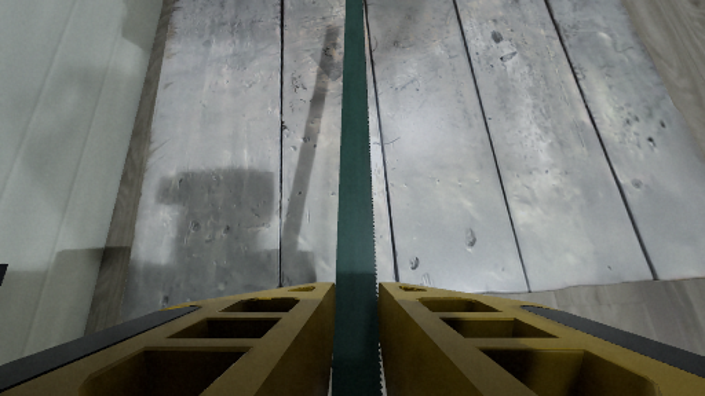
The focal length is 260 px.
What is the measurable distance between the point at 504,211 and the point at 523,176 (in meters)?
0.035

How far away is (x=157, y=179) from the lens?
0.704 ft

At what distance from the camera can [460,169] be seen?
8.30 inches

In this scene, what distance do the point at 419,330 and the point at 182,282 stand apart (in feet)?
0.692

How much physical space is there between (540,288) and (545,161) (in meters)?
0.102

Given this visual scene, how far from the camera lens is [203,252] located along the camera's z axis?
0.196m

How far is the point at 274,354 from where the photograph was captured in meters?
0.025

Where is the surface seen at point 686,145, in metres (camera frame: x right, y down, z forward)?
(0.278, -0.044, 0.213)

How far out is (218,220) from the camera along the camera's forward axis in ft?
0.665

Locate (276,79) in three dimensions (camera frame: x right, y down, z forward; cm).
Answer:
(-7.2, -11.3, 24.3)

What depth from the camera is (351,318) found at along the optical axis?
72mm

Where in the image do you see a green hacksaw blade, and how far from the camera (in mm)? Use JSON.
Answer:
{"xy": [354, 360], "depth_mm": 66}

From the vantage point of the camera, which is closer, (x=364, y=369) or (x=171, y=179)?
(x=364, y=369)

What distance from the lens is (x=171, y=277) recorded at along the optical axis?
191 mm

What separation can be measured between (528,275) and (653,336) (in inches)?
19.07

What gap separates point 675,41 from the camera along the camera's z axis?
2.005 ft

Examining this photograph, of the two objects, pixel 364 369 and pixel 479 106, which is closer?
pixel 364 369

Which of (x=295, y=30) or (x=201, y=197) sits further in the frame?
(x=295, y=30)
